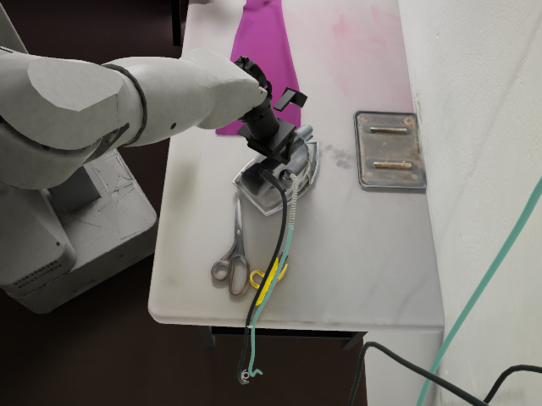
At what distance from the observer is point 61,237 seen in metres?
1.42

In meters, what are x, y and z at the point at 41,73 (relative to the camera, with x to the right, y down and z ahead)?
(-0.199, -0.112, 0.420)

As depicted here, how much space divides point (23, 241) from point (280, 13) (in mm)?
965

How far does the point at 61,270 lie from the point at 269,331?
25.79 inches

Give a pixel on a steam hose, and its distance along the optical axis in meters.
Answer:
[276,276], 0.912 meters

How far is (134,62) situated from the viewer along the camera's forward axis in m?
0.56

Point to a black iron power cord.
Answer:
(273, 180)

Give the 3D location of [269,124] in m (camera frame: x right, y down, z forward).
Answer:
(-0.002, -0.143, 0.886)

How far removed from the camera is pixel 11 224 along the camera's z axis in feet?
4.46

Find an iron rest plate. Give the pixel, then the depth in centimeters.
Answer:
[393, 153], 115.6 centimeters

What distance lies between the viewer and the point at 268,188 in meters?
1.00

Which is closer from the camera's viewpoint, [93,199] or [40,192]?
[40,192]

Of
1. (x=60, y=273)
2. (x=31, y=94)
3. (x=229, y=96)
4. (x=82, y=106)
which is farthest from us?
(x=60, y=273)

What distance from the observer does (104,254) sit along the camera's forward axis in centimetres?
152.6

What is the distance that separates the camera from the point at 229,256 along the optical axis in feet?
3.33

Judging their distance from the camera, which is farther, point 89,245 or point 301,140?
point 89,245

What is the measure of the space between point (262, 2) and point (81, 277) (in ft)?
3.33

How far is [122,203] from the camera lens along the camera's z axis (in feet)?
5.26

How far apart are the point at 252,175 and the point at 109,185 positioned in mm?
853

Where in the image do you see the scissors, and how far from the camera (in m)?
(226, 258), 1.013 m

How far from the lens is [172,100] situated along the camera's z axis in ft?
1.88
